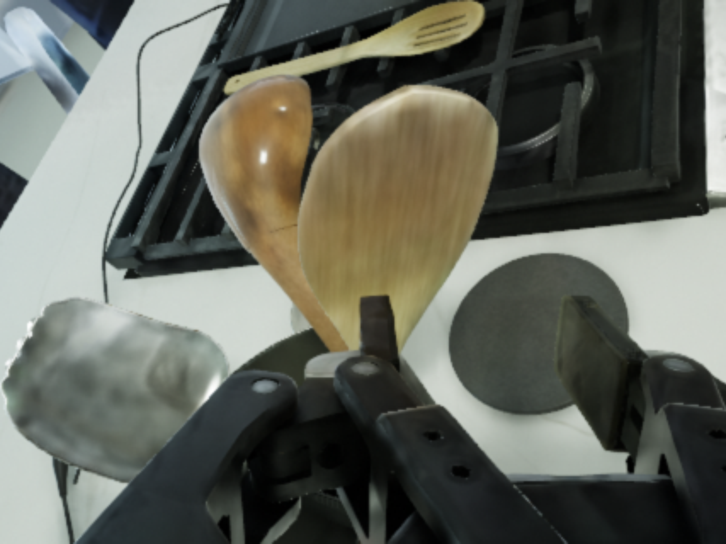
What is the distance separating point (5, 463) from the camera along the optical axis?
630 millimetres

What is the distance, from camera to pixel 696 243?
0.409 m

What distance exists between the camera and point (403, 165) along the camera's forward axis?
0.599ft

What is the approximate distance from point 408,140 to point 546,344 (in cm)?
26.8

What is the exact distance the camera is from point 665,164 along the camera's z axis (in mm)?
413

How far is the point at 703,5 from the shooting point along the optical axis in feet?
1.629

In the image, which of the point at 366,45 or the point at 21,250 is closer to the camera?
the point at 366,45

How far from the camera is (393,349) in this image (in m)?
0.139

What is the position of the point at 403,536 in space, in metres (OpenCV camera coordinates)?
(0.005, 0.034, 0.088)

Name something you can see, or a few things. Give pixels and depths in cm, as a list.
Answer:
- slotted wooden utensil (405, 43): 61.7 cm
- wooden spoon (373, 221): 19.4 cm
- stovetop grate (599, 184): 44.2 cm

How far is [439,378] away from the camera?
1.462ft

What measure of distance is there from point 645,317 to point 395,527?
0.335 meters

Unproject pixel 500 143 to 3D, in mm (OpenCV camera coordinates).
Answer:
(112, -105, 556)

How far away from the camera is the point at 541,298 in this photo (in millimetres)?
433

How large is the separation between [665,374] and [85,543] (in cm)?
10.0

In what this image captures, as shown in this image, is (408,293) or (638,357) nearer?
(638,357)

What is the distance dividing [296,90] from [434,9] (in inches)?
13.87

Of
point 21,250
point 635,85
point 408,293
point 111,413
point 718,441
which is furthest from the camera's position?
point 21,250
